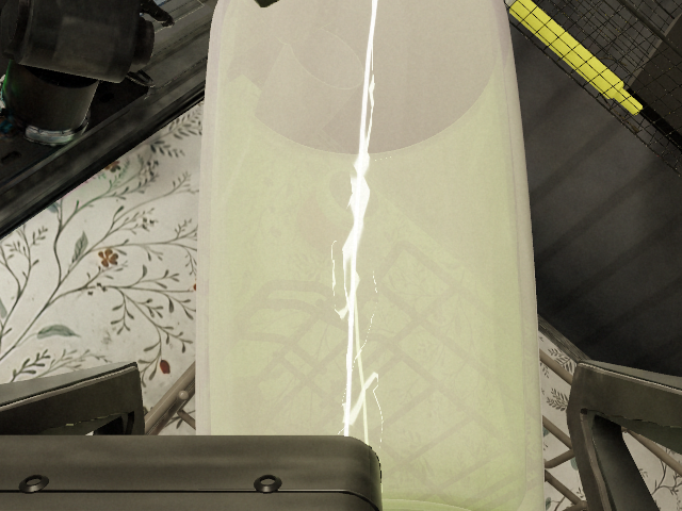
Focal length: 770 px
[request] How far does the camera sit from the spot at (591, 357), in meters?
[reply] Estimated at 0.903 metres.
[request] Depth of the spot at (20, 391) from the viewer, in meters?
[reply] 0.114 metres or so.
[request] What's the distance from my viewpoint to the spot at (578, 243), in meters?
[reply] The depth is 0.824 metres.
[request] For my depth test, please say which of the spot at (143, 180) and the spot at (60, 330) is the farther object.
[reply] My answer is the spot at (143, 180).
